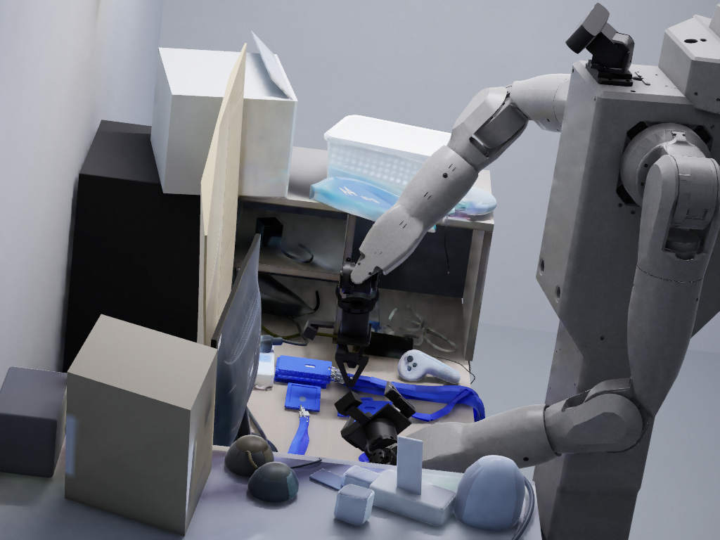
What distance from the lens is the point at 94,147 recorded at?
184.98 inches

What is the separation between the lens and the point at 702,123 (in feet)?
12.099

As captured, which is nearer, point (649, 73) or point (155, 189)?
point (649, 73)

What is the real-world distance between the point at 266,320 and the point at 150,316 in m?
0.260

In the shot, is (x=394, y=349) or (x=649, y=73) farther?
(x=394, y=349)

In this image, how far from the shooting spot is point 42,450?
3247mm

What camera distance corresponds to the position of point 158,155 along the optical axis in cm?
461.5

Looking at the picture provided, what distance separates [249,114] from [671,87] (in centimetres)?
105.3

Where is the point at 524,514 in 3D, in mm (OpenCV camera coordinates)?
(254, 378, 3329)

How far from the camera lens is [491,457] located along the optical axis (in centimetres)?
328.7

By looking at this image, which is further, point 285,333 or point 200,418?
point 285,333

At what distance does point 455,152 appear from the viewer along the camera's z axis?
4327mm

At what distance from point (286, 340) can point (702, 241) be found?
116.3cm

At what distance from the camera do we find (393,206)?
432.2 centimetres

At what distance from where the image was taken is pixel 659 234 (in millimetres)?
3567

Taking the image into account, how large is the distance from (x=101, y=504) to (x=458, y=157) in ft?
4.532

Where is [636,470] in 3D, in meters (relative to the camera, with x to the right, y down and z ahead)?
(0.507, 0.367, 3.948)
